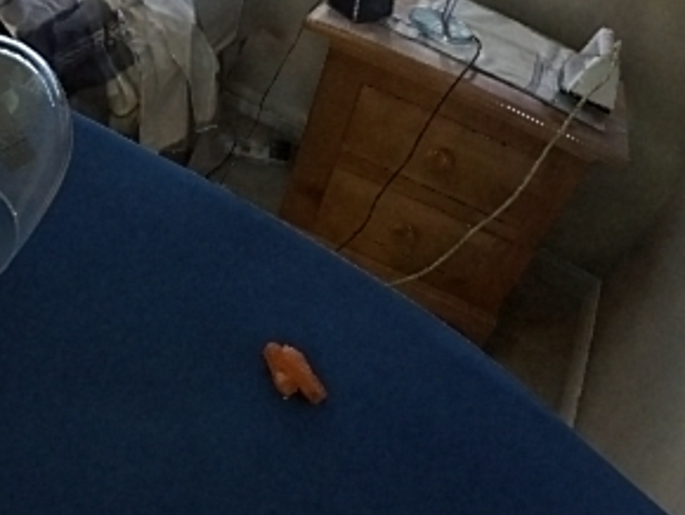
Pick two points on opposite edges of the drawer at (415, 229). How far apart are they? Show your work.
Physical size ≈ 37.2 cm
Opposite edges: (326, 189), (484, 261)
Size in pixels = √((484 - 326)² + (261 - 189)²) = 174 px
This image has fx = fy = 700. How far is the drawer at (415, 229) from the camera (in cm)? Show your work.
Depth = focal length × physical size / size in pixels = 700 × 37.2 / 174 = 149.7 cm
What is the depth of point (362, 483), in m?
0.340
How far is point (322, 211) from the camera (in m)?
1.528
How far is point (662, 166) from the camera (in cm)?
155.6
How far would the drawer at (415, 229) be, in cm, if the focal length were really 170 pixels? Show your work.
Depth = focal length × physical size / size in pixels = 170 × 37.2 / 174 = 36.3 cm
